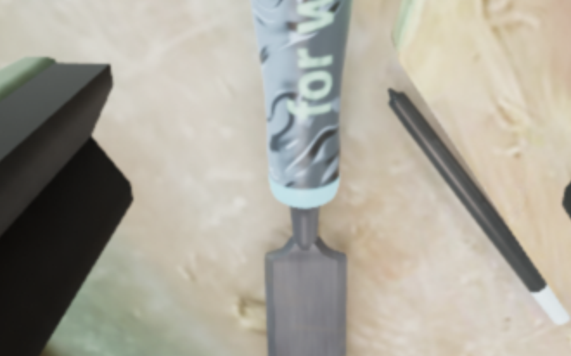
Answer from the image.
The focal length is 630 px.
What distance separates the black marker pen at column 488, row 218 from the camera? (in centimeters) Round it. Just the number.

24

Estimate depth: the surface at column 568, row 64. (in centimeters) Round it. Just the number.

18

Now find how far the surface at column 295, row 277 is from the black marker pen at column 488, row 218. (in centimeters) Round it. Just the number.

8

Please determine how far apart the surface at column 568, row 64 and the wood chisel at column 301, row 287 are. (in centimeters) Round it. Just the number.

13

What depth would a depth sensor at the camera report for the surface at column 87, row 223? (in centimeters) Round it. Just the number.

8

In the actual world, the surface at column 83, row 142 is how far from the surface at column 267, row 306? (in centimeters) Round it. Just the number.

18

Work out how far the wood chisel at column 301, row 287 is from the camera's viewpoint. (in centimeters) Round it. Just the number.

25

